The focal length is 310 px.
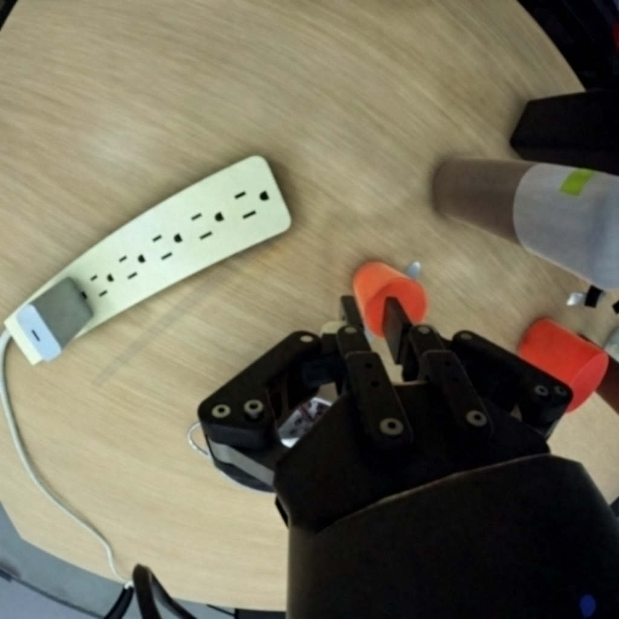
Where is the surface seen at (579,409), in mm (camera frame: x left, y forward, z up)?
(-483, 376, -179)

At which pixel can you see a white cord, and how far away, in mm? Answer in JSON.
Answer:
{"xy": [90, 528], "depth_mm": 365}

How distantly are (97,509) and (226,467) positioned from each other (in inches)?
19.77

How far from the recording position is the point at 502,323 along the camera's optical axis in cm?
25.9

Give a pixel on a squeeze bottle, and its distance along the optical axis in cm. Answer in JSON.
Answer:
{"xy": [471, 192], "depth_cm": 14.8}

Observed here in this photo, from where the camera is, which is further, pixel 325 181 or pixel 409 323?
pixel 325 181

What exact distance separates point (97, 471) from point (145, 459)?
100mm

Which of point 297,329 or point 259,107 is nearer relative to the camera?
point 259,107

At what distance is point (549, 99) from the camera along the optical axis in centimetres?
14.1

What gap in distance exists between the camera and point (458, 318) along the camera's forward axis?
248 mm

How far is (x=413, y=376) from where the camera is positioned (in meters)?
0.129

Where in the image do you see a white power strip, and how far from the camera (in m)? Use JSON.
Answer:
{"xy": [144, 256], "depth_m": 0.174}

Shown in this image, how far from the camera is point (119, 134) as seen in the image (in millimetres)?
155

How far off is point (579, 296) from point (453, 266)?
0.109 meters

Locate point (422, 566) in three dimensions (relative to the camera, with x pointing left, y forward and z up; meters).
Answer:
(-0.015, 0.028, -0.033)

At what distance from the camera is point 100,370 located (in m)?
0.231

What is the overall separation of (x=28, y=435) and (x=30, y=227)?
29.6 cm

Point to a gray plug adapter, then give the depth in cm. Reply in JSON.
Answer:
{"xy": [59, 321], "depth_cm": 14.8}

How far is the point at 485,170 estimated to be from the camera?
0.451 ft

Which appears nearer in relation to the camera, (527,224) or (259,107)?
(527,224)

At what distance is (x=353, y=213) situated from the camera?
0.200 metres
